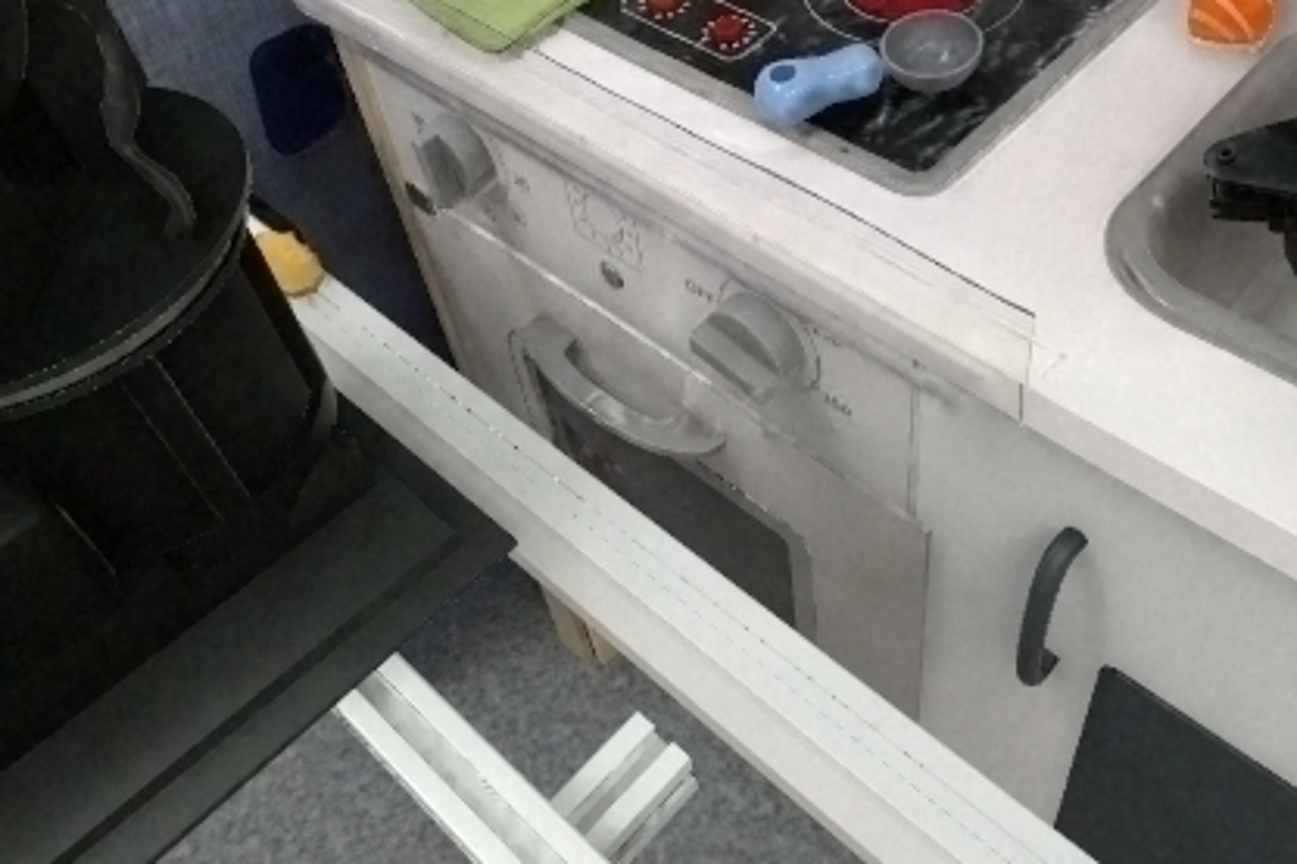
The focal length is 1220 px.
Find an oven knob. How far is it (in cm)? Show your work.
Position in the image: (441, 141)
Edges: (432, 118), (472, 199)
Span in the image = sqrt((472 - 432)**2 + (199 - 118)**2) = 90 px
Real span ~ 3.9 cm
Distance from the camera = focal length * real span / span in the image = 1220 * 3.9 / 90 = 52.9 cm
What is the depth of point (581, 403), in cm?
56.6
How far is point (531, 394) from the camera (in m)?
0.688
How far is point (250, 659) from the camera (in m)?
0.308
